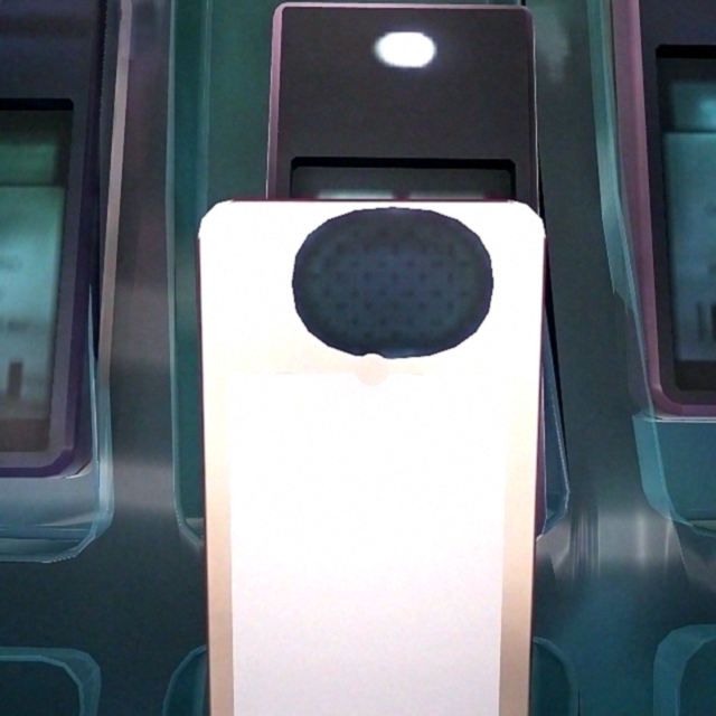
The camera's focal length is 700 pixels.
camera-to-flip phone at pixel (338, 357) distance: 10.7 centimetres.
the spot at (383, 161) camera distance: 13.6 centimetres.
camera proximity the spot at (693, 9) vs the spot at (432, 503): The spot at (432, 503).
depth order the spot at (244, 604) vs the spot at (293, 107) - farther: The spot at (293, 107).
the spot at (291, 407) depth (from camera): 10.8 centimetres.
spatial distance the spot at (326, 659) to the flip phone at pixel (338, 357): 4.9 centimetres.
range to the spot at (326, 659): 11.2 centimetres.
